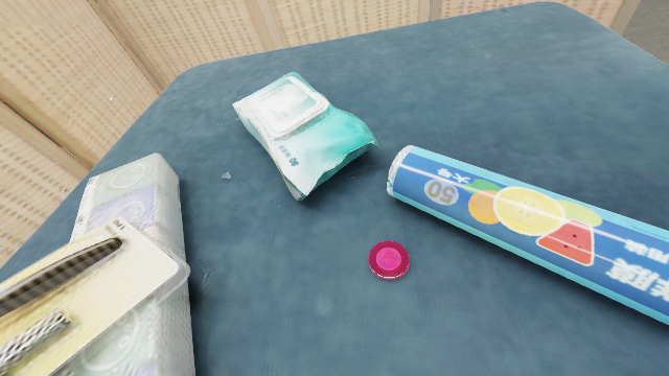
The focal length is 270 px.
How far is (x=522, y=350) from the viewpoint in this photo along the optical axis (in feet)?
0.497

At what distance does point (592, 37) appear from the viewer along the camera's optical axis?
13.32 inches

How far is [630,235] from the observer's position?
0.448 ft

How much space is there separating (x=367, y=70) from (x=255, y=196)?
0.259m

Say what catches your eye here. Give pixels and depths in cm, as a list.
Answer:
- pink round magnet (397, 262): 19.2 cm
- green wet wipes pack (279, 116): 26.0 cm

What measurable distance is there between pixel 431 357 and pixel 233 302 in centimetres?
14.3

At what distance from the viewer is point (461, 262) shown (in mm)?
190

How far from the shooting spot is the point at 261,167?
30.2 centimetres

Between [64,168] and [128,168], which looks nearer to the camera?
[128,168]

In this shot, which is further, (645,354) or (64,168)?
(64,168)

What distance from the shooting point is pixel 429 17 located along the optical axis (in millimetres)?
867

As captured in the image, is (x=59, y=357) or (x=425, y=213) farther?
(x=425, y=213)

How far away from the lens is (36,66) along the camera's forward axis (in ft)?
1.866

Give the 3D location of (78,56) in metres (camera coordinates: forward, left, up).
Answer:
(0.686, 0.658, 0.337)

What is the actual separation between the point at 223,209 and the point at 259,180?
0.156ft

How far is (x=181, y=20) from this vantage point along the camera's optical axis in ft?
2.777

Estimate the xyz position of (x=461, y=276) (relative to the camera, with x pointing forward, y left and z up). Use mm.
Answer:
(184, -88, -61)

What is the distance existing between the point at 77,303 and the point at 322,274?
154 millimetres
